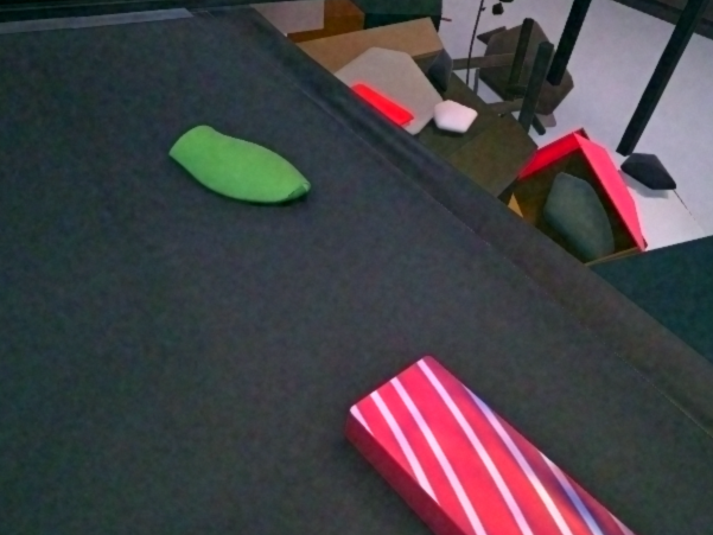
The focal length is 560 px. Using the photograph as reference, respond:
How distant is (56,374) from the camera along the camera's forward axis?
14.0 cm

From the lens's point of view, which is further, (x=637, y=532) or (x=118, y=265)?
(x=118, y=265)

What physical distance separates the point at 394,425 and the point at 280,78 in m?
0.21

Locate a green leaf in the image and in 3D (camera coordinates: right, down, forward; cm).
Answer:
(246, 169), at (-4.0, -3.6, 20.4)

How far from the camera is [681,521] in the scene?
0.13 meters

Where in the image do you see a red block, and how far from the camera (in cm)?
[514, 498], 11.9 cm

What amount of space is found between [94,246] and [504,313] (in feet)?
0.43

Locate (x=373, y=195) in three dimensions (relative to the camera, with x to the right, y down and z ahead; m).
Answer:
(0.006, -0.028, 0.216)

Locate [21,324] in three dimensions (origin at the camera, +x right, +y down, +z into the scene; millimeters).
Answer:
(-91, 15, 150)

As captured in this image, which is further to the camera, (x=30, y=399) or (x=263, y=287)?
(x=263, y=287)

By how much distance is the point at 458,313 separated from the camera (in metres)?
0.17

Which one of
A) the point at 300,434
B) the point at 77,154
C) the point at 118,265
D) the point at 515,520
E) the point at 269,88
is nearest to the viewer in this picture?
the point at 515,520

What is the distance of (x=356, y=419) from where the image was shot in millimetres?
129

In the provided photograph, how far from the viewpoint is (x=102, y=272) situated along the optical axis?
0.17m

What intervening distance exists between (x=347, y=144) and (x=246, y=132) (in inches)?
1.73

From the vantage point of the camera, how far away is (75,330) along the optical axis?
0.15 metres

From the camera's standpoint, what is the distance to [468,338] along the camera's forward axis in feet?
0.55

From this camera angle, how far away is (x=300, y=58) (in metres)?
0.31

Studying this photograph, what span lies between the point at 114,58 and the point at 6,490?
22.9cm
